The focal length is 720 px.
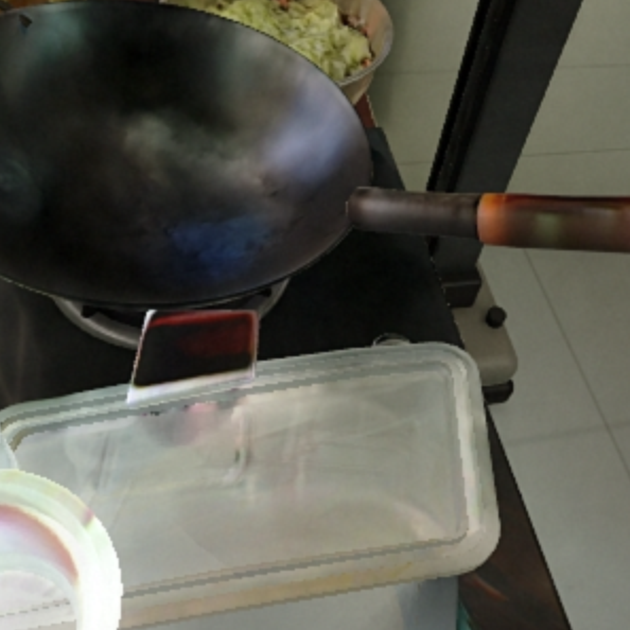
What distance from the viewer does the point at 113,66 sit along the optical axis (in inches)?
25.85

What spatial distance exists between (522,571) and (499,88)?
0.795 m

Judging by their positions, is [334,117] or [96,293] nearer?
[96,293]

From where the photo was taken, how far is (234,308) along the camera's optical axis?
62.8cm

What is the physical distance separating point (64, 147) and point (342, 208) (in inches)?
9.88

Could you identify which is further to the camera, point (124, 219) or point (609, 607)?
point (609, 607)

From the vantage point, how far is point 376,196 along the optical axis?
0.513m

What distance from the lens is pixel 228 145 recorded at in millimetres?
664

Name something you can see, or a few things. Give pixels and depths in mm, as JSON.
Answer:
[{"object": "black wok", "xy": [26, 189], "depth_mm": 592}, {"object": "clear food box lid", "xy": [236, 455], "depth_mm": 349}]

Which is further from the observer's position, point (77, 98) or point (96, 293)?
point (77, 98)

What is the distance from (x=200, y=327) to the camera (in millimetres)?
356

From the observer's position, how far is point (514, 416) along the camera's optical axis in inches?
62.91

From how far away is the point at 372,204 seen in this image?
51.2cm

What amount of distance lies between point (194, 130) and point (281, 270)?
211 millimetres

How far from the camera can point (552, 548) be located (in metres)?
1.427

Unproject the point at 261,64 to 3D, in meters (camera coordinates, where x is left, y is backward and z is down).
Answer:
(0.048, -0.660, -0.227)

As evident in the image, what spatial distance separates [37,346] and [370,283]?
0.288 meters

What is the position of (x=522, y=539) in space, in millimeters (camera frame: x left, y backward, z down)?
(-155, -531, 167)
